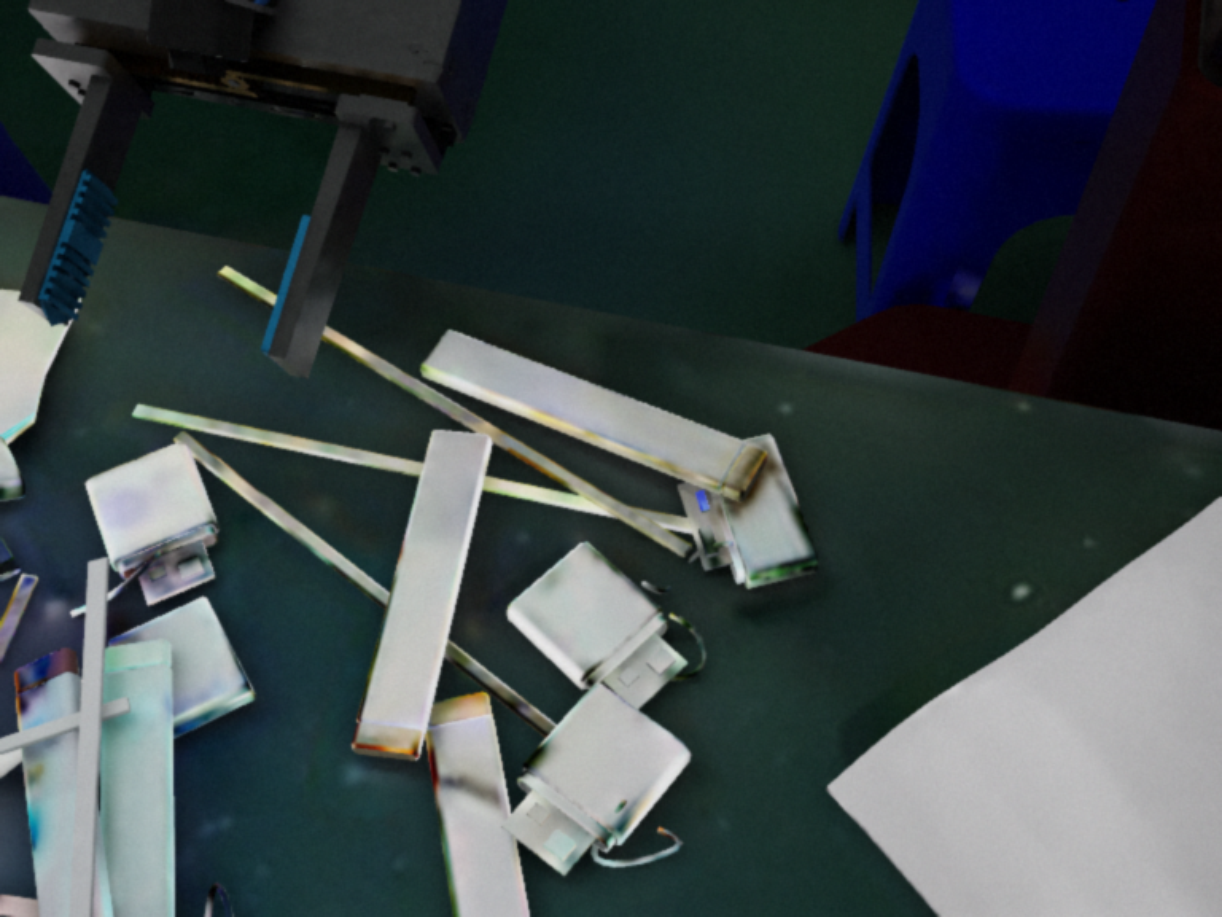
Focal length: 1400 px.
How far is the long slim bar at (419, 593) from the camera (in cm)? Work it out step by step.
Physical span ≈ 2.4 cm
Endpoints: (391, 587), (454, 601)
Span in pixels = √((454 − 391)² + (601 − 587)²) = 65 px
Depth = focal length × physical span ÷ span in pixels = 1400 × 2.4 ÷ 65 = 51.7 cm
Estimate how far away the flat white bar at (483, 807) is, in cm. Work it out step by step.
Physical span ≈ 2.4 cm
Endpoints: (437, 815), (509, 803)
Span in pixels = √((509 − 437)² + (815 − 803)²) = 73 px
Depth = focal length × physical span ÷ span in pixels = 1400 × 2.4 ÷ 73 = 46.0 cm
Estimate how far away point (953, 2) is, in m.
1.158
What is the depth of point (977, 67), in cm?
111.5
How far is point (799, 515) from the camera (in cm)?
51.7
